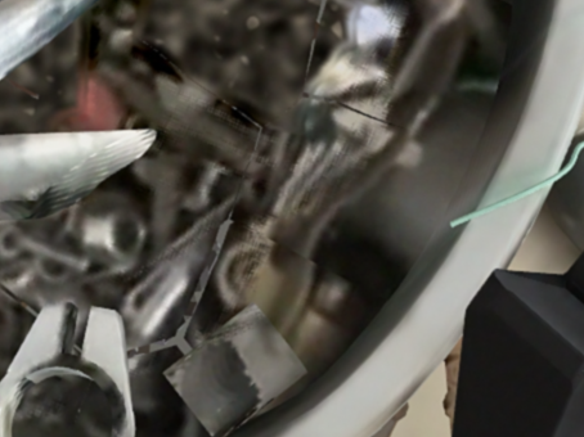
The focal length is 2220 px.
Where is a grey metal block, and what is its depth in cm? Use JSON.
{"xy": [250, 360], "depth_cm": 53.4}
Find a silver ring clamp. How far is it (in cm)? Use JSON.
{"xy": [50, 339], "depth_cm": 54.5}
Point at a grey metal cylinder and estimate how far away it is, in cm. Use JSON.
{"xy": [16, 165], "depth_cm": 54.8}
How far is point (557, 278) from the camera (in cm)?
30.2
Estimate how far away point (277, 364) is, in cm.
53.6
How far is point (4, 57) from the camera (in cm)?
55.3
